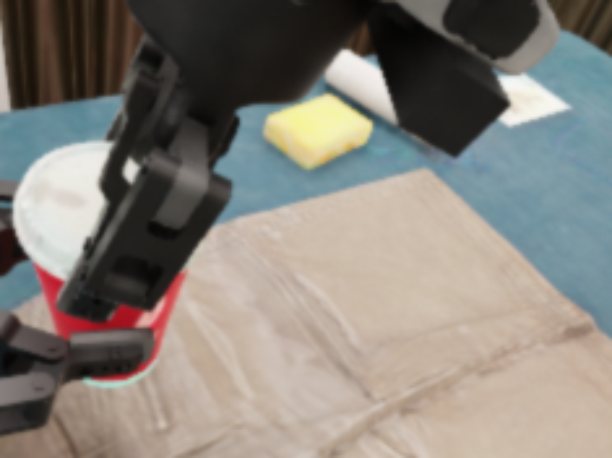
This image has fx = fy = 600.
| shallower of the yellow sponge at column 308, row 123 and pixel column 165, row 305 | Pixel column 165, row 305 |
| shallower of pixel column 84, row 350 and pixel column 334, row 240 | Pixel column 84, row 350 |
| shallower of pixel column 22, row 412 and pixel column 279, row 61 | Pixel column 279, row 61 |
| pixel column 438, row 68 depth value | 0.181 m |
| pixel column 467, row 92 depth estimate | 0.181 m |
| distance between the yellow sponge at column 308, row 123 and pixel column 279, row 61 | 0.449 m |
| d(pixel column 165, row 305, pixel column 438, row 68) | 0.168 m |
